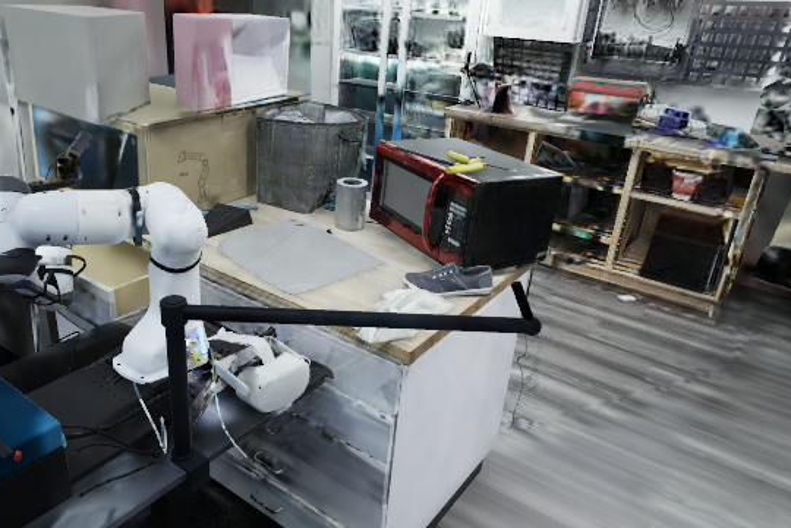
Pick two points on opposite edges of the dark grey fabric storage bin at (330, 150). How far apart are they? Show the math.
True size ≈ 39.4 cm
Edge pixels: (256, 157), (366, 157)
Size in the image = 366 − 256 = 110 px
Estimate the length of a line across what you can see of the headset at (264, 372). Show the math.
True size ≈ 23.7 cm
Edge pixels: (209, 350), (304, 389)
Size in the image = √((304 − 209)² + (389 − 350)²) = 103 px
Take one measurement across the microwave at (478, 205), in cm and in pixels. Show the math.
True size ≈ 57.0 cm
Edge pixels: (372, 190), (554, 216)
Size in the image = √((554 − 372)² + (216 − 190)²) = 184 px
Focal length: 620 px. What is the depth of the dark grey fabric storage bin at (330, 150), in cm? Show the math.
Distance = focal length × true size ÷ size in the image = 620 × 39.4 ÷ 110 = 222.1 cm
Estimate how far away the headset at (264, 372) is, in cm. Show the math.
Distance = focal length × true size ÷ size in the image = 620 × 23.7 ÷ 103 = 142.7 cm
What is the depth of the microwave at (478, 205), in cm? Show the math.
Distance = focal length × true size ÷ size in the image = 620 × 57.0 ÷ 184 = 192.1 cm
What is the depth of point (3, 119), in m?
2.266
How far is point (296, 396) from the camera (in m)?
1.376
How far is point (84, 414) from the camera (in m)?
1.286
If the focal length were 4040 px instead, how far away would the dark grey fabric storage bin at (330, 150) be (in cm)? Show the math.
Distance = focal length × true size ÷ size in the image = 4040 × 39.4 ÷ 110 = 1447.1 cm
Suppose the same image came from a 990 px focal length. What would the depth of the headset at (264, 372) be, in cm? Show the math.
Distance = focal length × true size ÷ size in the image = 990 × 23.7 ÷ 103 = 227.8 cm
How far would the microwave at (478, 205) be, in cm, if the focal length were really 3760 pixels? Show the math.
Distance = focal length × true size ÷ size in the image = 3760 × 57.0 ÷ 184 = 1164.8 cm
